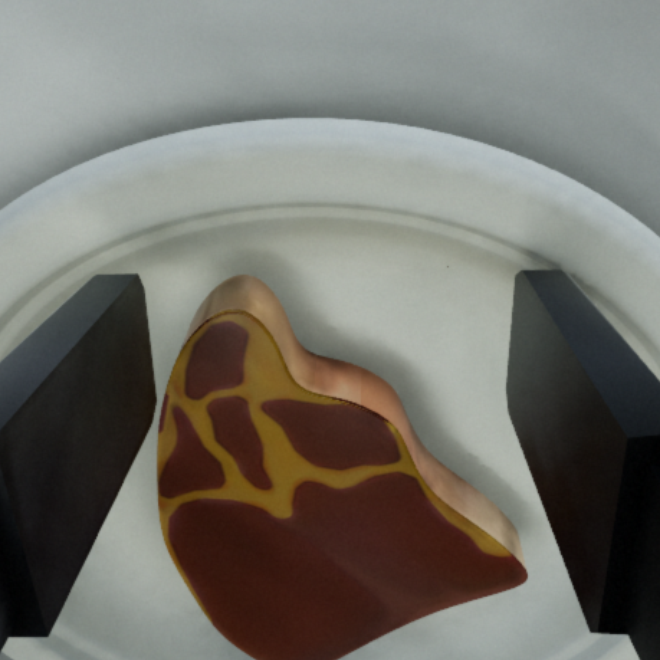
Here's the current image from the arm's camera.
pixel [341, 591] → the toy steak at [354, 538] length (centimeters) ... 1.6
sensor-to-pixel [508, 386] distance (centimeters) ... 8.9
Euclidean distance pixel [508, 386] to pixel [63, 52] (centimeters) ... 7.6
